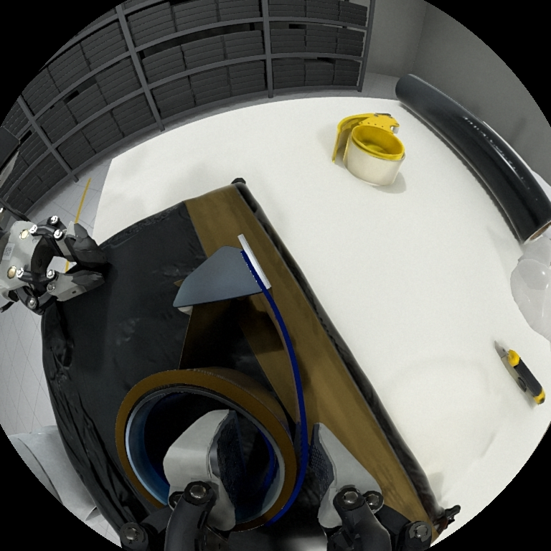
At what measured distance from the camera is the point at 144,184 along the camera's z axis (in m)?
0.279

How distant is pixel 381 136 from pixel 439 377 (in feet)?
1.049

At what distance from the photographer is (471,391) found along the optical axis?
0.142 meters

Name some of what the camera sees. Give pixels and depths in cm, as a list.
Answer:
- brown tape roll (141, 394): 7.8 cm
- blue tape dispenser (199, 348): 10.3 cm
- black stretch film roll (462, 132): 25.2 cm
- yellow tape dispenser (368, 135): 25.1 cm
- clear tape roll (354, 156): 24.0 cm

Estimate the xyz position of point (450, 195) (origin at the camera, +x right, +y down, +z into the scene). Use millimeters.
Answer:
(283, -130, 252)

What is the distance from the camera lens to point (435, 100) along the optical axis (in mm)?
279

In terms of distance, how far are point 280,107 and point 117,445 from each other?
0.549 meters

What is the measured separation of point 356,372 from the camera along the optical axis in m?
0.130

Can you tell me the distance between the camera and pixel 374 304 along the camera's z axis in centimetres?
19.1

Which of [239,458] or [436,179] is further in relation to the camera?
[436,179]

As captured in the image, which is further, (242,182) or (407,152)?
(407,152)

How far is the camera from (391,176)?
0.238 meters

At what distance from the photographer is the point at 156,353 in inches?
5.13

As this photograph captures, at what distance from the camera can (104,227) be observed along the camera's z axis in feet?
0.821

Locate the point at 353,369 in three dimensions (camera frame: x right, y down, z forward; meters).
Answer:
(0.053, 0.064, 0.130)

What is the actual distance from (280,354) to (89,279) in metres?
0.164

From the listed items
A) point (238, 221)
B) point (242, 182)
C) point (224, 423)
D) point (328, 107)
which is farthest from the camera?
point (328, 107)

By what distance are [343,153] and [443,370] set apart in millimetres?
318
